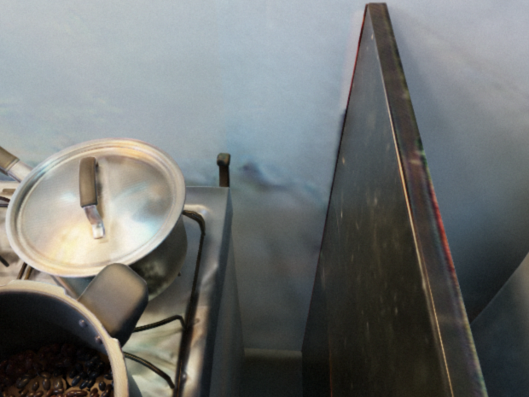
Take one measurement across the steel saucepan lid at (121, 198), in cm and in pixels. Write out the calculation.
True size ≈ 18.2 cm
Opposite edges: (6, 235), (184, 178)
Size in the image = √((184 - 6)² + (235 - 178)²) = 187 px
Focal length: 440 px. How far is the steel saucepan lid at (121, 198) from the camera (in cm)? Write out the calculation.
Distance from the camera = focal length · true size / size in the image = 440 · 18.2 / 187 = 42.8 cm
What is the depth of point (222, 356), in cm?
66.2
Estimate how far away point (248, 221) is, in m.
0.837
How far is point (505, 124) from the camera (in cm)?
60.4
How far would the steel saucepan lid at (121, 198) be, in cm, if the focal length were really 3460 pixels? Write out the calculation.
Distance from the camera = focal length · true size / size in the image = 3460 · 18.2 / 187 = 336.7 cm
